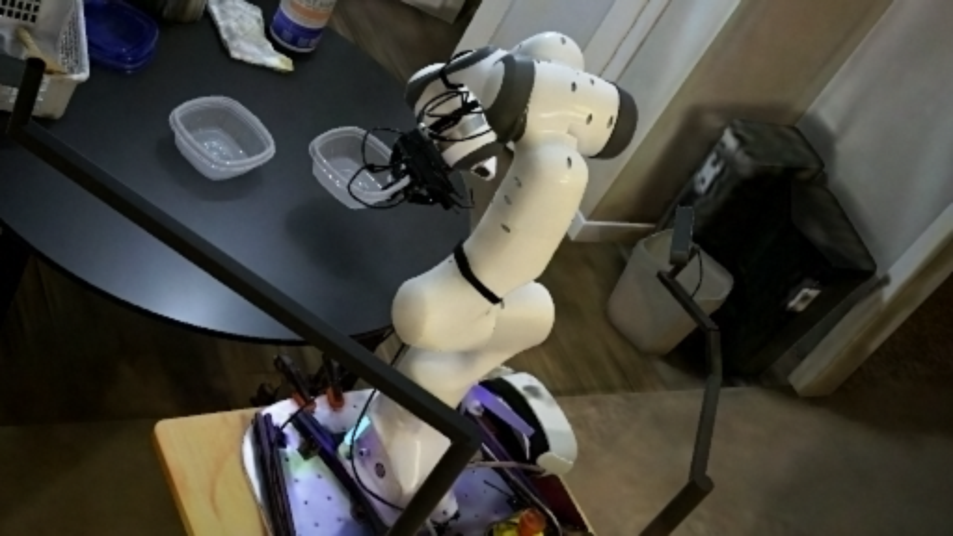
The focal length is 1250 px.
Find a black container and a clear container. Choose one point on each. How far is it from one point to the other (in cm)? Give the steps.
Black container: pixel (806, 248), depth: about 363.7 cm
Clear container: pixel (207, 168), depth: about 227.0 cm
Difference across the image: about 145.3 cm
Depth difference = 363.7 - 227.0 = 136.7 cm
Distance = sqrt(difference across the image^2 + depth difference^2) = sqrt(145.3^2 + 136.7^2) = 199.5 cm
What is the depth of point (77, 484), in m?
2.61
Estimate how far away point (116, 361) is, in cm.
288.8
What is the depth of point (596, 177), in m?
4.00
